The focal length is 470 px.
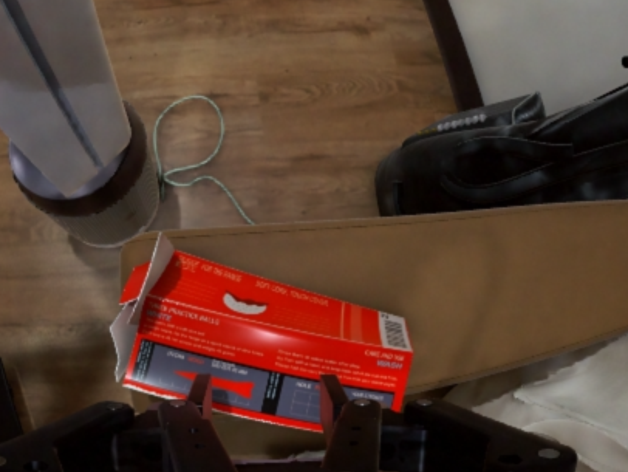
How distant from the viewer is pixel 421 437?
0.423ft

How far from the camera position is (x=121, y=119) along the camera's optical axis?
18.67 inches

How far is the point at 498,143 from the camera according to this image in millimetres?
613

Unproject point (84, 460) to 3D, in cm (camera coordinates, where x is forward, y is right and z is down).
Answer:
(10.3, -5.7, 6.0)

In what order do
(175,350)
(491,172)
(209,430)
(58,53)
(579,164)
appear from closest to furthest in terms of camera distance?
(209,430) → (175,350) → (58,53) → (579,164) → (491,172)

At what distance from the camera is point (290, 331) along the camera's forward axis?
0.20 metres

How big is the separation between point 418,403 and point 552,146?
502mm

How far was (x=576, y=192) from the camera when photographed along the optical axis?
1.724 feet

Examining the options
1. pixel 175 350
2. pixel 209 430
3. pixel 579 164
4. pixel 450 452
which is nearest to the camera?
pixel 209 430

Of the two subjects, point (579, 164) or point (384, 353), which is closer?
point (384, 353)

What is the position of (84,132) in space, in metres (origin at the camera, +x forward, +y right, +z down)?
(0.423, -0.229, -0.101)

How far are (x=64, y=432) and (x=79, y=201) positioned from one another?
0.56m

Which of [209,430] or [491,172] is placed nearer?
[209,430]

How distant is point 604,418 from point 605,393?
0.067 ft

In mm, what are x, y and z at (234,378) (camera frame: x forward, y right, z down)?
(202, -34, 64)

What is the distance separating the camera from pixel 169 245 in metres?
0.21

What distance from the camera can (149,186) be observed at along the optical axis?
76.1 cm

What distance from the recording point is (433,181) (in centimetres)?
75.3

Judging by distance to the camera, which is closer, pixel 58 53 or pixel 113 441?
pixel 113 441

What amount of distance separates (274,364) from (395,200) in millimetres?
703

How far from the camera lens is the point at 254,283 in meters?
0.24

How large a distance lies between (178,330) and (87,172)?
38.0 centimetres

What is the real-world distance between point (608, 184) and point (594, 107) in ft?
0.31
